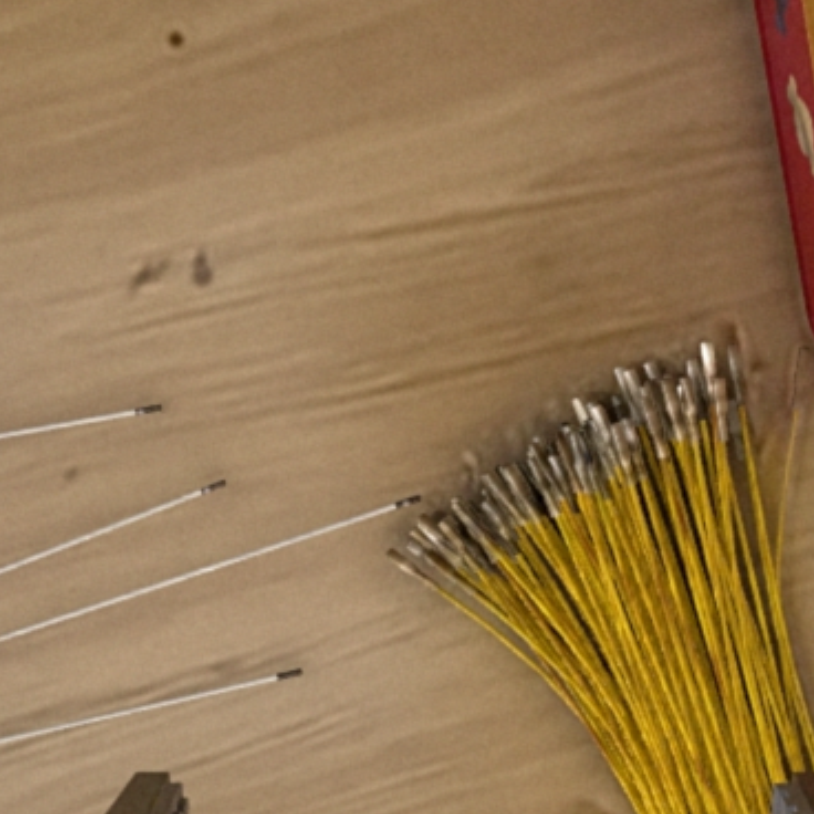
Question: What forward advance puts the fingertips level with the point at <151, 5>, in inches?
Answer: 4.0 inches forward.

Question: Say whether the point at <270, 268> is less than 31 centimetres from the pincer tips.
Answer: yes

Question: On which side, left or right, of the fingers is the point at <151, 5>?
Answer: It's left for the point at <151, 5>.

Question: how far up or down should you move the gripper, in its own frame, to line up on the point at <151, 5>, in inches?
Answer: You'd move 5.0 inches up.

